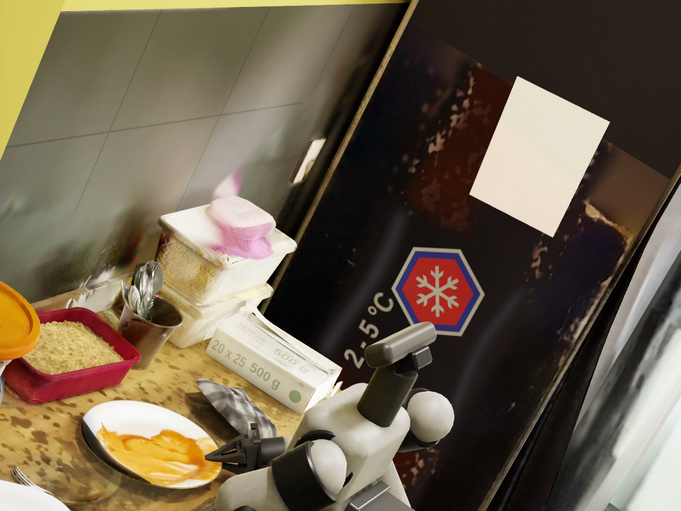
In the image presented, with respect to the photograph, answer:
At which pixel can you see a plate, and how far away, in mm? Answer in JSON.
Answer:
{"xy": [126, 443], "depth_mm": 2708}

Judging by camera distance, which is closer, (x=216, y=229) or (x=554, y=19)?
(x=216, y=229)

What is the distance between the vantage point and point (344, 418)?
2.195m

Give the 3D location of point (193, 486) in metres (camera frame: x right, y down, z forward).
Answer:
(-0.259, 0.406, 2.619)

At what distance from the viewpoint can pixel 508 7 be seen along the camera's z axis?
3.406 meters

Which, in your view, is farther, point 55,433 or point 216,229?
point 216,229

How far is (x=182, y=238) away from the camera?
304.8 cm

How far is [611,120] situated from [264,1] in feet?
2.813

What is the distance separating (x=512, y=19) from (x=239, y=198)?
0.755m

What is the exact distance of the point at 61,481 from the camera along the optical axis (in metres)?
2.528

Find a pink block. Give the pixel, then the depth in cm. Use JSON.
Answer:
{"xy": [230, 213], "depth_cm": 318.6}

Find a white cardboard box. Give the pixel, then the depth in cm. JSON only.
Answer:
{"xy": [268, 366], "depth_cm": 311.6}

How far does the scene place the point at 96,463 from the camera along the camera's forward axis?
2.622m

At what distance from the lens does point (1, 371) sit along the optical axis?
2316 millimetres

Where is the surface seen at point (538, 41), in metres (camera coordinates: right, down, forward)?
(0.450, -0.486, 3.388)

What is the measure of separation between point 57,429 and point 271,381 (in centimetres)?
58.8

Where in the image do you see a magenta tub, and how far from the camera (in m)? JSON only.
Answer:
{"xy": [26, 375], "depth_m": 2.675}

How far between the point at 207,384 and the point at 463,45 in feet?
3.544

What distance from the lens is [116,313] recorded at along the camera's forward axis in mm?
3141

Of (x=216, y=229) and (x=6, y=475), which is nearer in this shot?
(x=6, y=475)

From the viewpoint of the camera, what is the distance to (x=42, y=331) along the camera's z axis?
280.2cm

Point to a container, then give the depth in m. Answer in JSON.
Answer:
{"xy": [184, 243], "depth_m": 3.050}
